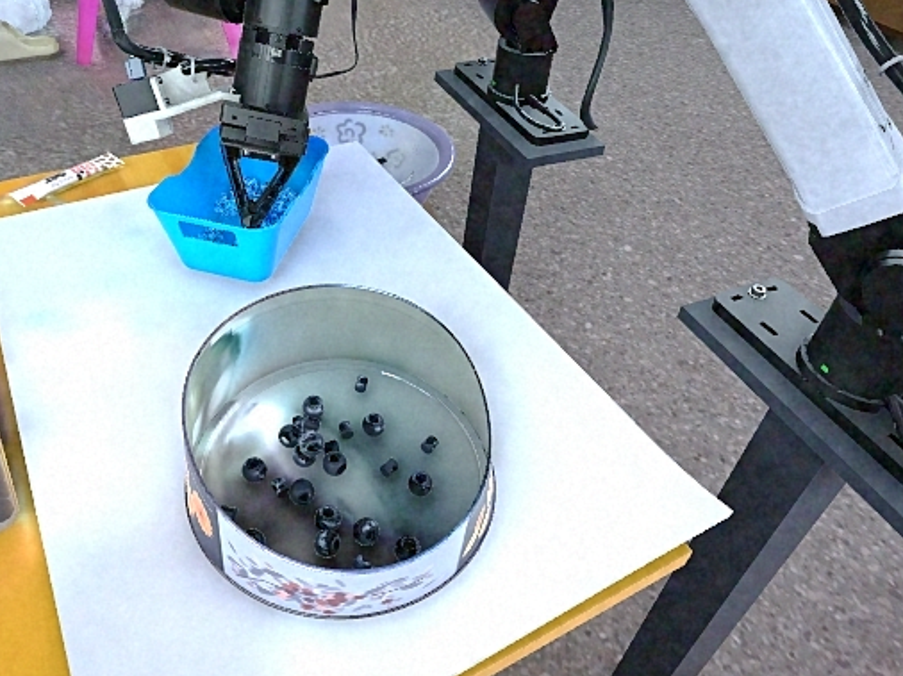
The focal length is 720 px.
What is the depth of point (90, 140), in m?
1.700
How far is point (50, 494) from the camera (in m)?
0.434
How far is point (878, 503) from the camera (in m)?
0.435
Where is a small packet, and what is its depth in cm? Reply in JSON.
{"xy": [57, 179], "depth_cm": 69.5}
